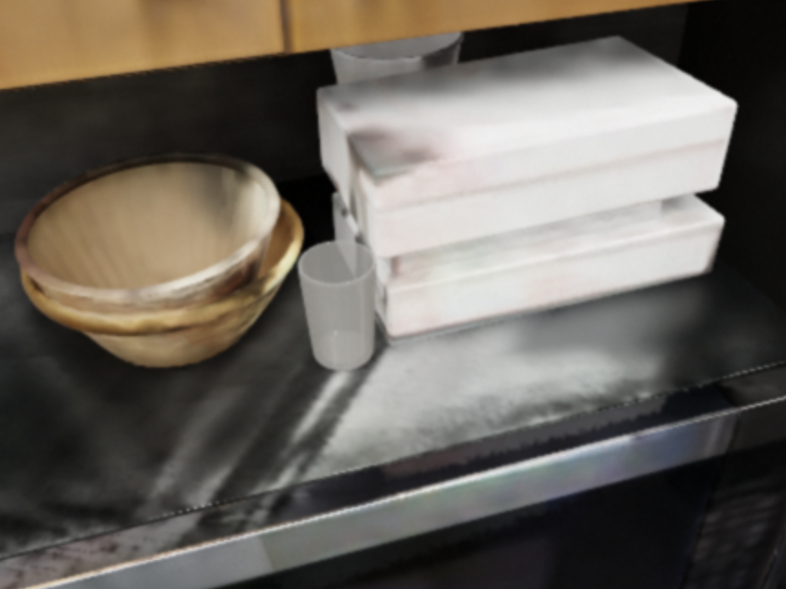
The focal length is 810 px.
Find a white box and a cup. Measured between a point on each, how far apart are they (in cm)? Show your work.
White box: at (490, 189), depth ≈ 46.4 cm
Cup: at (342, 322), depth ≈ 47.1 cm
Offset in the image plane ≈ 11.4 cm
Depth offset = 47.1 - 46.4 = 0.7 cm
Straight-line distance = √(offset in the image plane² + depth offset²) = √(11.4² + 0.7²) = 11.4 cm
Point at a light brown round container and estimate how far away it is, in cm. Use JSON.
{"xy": [151, 233], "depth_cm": 56.3}
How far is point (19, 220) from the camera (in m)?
0.776
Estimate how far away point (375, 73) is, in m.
0.574
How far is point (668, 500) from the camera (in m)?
0.484
